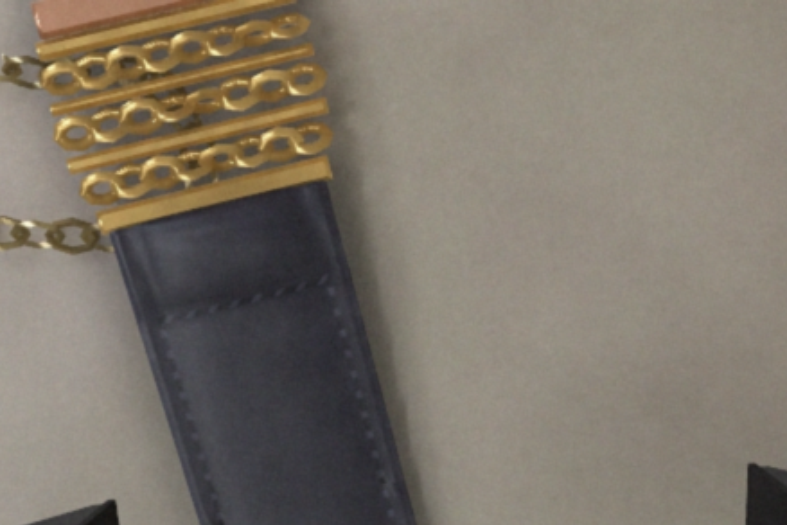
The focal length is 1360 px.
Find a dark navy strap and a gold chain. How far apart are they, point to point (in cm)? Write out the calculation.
Dark navy strap: pixel (223, 322), depth ~ 20.5 cm
Gold chain: pixel (51, 232), depth ~ 20.7 cm
Offset across the image ~ 3.0 cm
Depth offset = 20.7 - 20.5 = 0.2 cm
Total distance = sqrt(offset across the image**2 + depth offset**2) = sqrt(3.0**2 + 0.2**2) = 3.0 cm
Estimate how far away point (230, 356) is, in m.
0.206
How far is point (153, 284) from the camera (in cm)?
20.2
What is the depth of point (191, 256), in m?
0.200
